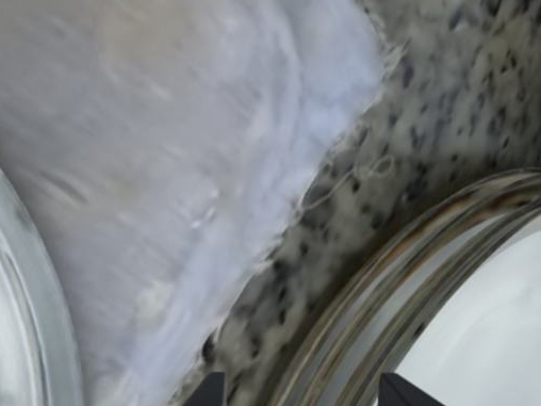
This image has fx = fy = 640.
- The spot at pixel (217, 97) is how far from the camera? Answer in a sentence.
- In this image, the depth of the spot at pixel (217, 97) is roughly 218 mm.
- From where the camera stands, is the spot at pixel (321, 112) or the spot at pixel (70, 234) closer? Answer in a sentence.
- Measured from the camera, the closer of the spot at pixel (321, 112) and the spot at pixel (70, 234) is the spot at pixel (70, 234).
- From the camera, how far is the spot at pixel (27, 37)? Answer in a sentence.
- The distance between the lens and the spot at pixel (27, 37) is 173 mm.
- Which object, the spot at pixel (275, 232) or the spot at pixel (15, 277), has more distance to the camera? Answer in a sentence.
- When the spot at pixel (275, 232) and the spot at pixel (15, 277) are compared by camera distance, the farther is the spot at pixel (275, 232).
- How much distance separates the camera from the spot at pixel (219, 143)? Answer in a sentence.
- The depth at the spot at pixel (219, 143) is 225 mm.
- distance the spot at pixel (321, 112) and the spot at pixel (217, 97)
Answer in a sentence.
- Between the spot at pixel (321, 112) and the spot at pixel (217, 97), the distance is 51 mm.
